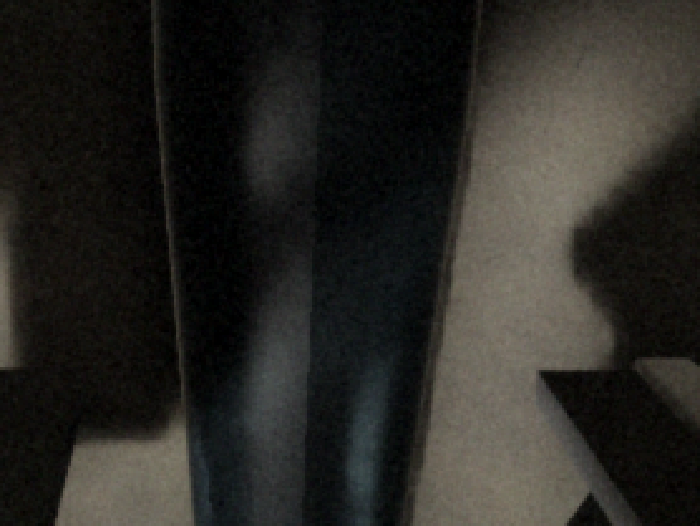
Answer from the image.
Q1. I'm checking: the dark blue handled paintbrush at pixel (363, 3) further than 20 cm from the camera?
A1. No

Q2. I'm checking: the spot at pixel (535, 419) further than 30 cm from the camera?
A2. No

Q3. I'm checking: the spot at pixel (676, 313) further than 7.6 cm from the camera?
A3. Yes

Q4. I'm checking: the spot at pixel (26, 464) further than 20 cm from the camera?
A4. No

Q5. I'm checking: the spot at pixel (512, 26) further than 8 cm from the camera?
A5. Yes

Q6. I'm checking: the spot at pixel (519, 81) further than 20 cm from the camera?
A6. No

